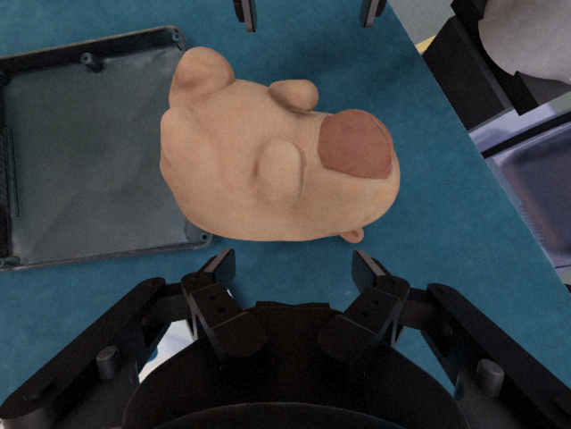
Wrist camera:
Estimate, in the real 3D scene, the distance from the brown plush toy @ (339, 165) to pixel (514, 329).
A) 0.474 m B) 0.187 m C) 0.117 m D) 0.298 m
D
Determine the distance from pixel (86, 167) to pixel (47, 240).
A) 0.192 m B) 0.108 m C) 0.341 m
B
So which is further, pixel (255, 197) or pixel (514, 329)?
A) pixel (255, 197) B) pixel (514, 329)
B
what is distance of the brown plush toy @ (339, 165) to the camera
A) 0.136 m B) 0.228 m
A
Pixel (292, 262) is less than 0.5 m from camera, true?
A) Yes B) No
A
